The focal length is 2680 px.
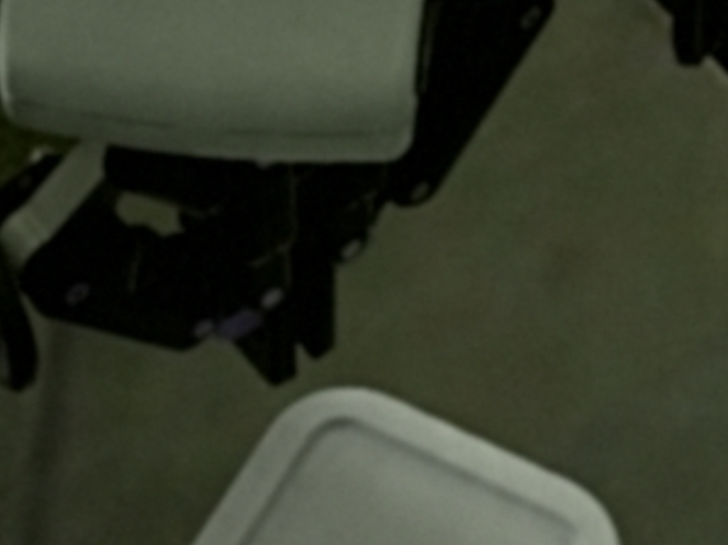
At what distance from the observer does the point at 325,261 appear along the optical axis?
58.5cm

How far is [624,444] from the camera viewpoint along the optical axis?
92.8 cm

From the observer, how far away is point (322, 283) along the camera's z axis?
587mm

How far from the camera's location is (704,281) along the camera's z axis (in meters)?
0.965

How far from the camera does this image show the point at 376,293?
3.156 feet

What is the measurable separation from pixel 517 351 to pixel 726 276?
0.083 m

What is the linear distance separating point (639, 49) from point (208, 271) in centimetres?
48.9

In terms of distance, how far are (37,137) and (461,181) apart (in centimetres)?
60.8

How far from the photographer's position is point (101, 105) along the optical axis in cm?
40.4

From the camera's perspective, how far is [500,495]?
730 millimetres

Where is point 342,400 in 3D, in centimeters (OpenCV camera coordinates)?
(-0.6, 3.6, 74.5)

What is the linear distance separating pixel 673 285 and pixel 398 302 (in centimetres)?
9.9

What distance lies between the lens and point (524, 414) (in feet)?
3.064

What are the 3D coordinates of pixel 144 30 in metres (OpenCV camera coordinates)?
(-0.033, -0.036, 0.402)

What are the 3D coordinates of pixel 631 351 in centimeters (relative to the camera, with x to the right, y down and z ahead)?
(9.5, 2.8, 94.9)

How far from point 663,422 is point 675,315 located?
0.045 meters

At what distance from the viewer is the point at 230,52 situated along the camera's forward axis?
400 millimetres
